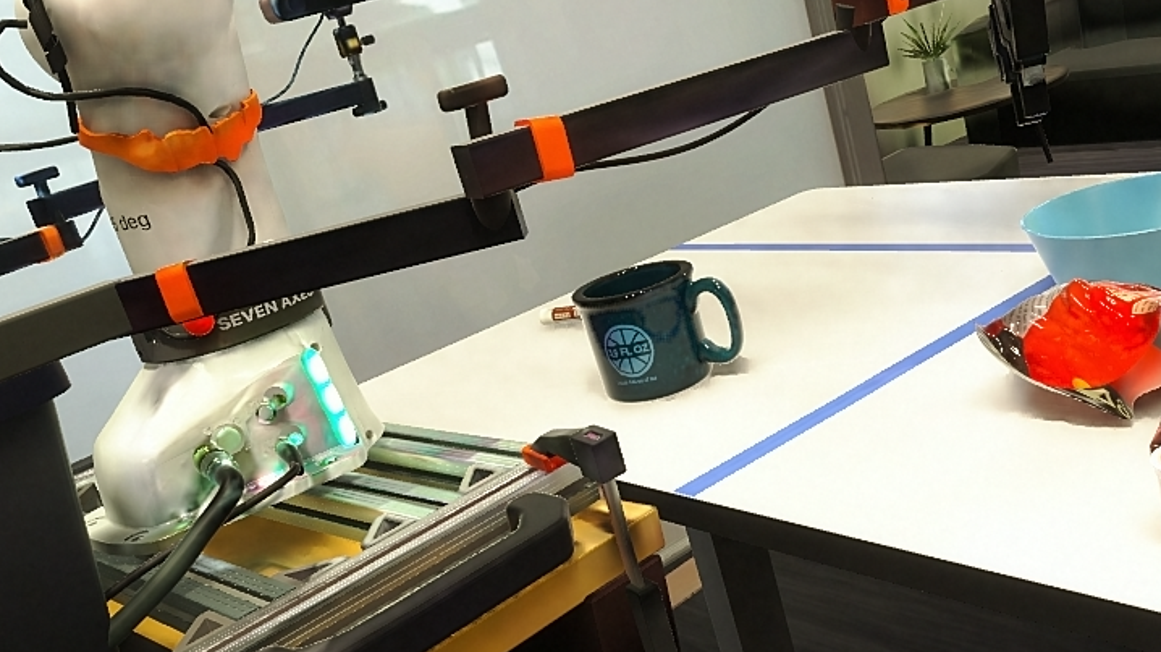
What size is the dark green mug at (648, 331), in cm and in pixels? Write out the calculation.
Actual size ≈ 12.6 cm
Edge pixels: (591, 352), (735, 300)
Size in pixels = sqrt((735 - 591)^2 + (352 - 300)^2) = 153 px
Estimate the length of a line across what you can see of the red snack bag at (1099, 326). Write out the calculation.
Actual size ≈ 7.4 cm
Edge pixels: (1072, 396), (1116, 283)
Size in pixels = sqrt((1116 - 1072)^2 + (396 - 283)^2) = 121 px
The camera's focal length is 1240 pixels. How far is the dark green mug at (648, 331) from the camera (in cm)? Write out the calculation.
Distance from the camera = focal length * actual size / size in pixels = 1240 * 12.6 / 153 = 102.1 cm
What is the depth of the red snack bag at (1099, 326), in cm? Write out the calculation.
Distance from the camera = focal length * actual size / size in pixels = 1240 * 7.4 / 121 = 75.8 cm
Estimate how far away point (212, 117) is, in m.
0.818
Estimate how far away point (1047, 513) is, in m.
0.678
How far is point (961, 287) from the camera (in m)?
1.107
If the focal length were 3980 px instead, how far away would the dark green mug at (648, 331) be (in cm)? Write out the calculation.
Distance from the camera = focal length * actual size / size in pixels = 3980 * 12.6 / 153 = 327.8 cm
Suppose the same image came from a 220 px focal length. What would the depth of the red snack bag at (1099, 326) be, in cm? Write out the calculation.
Distance from the camera = focal length * actual size / size in pixels = 220 * 7.4 / 121 = 13.5 cm
